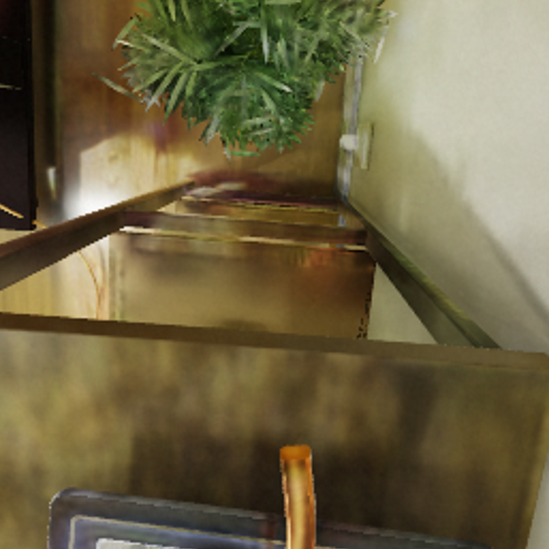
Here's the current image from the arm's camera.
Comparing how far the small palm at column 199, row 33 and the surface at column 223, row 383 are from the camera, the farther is the small palm at column 199, row 33.
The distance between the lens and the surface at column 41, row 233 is 0.367 m.
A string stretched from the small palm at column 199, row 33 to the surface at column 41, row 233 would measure 0.285 m.
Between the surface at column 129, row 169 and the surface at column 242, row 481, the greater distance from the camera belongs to the surface at column 129, row 169.
